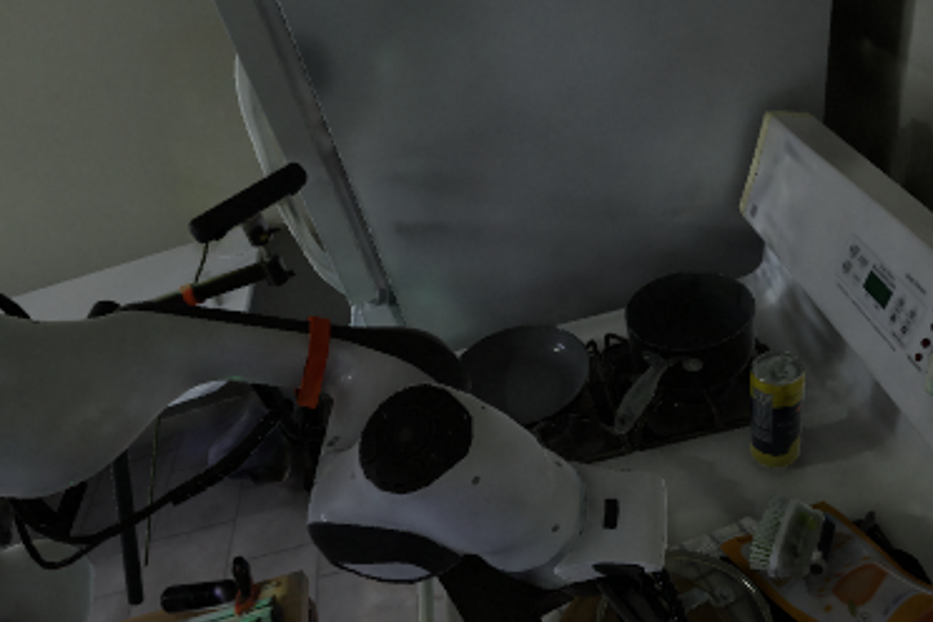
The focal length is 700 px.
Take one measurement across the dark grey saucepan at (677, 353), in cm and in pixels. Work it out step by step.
Real size ≈ 15.1 cm
Edge pixels: (629, 349), (749, 360)
Size in the image = √((749 − 629)² + (360 − 349)²) = 121 px
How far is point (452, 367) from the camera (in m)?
0.515
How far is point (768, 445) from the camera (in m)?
0.829
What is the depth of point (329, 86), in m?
0.916
